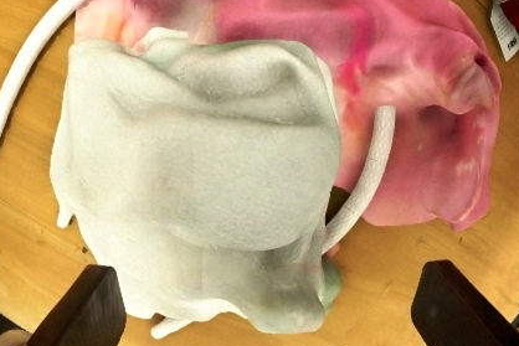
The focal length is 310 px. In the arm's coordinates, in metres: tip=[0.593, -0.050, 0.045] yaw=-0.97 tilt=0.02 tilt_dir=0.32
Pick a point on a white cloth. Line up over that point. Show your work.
White cloth: pixel (149, 130)
Spot straight below the gripper: (265, 229)
Error right in the image ≈ -0.044 m
Error up in the image ≈ 0.038 m
Image right, in the arm's axes = (cos(yaw), sin(yaw)) = (cos(-0.97), sin(-0.97)) = (0.565, -0.825)
Image up, in the arm's axes = (-sin(yaw), cos(yaw)) = (0.825, 0.565)
Move = error right × image right + error up × image up = -0.044 × (0.565, -0.825) + 0.038 × (0.825, 0.565) = (0.006, 0.058) m
Target = tip + move = (0.593, -0.050) + (0.006, 0.058) = (0.599, 0.008) m
Distance to move = √(0.006² + 0.058²) = 0.058 m
Lined up already (within 0.02 m)? 0.058 ≥ 0.02, so no
